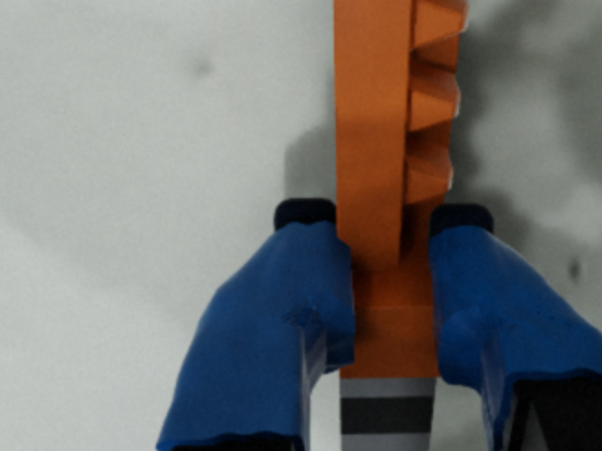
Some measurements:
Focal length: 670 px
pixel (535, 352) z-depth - 3.2 in
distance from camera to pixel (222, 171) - 5.1 in
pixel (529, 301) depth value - 3.5 in
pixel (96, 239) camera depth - 5.5 in
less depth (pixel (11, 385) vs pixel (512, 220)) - pixel (512, 220)
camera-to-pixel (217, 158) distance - 5.0 in
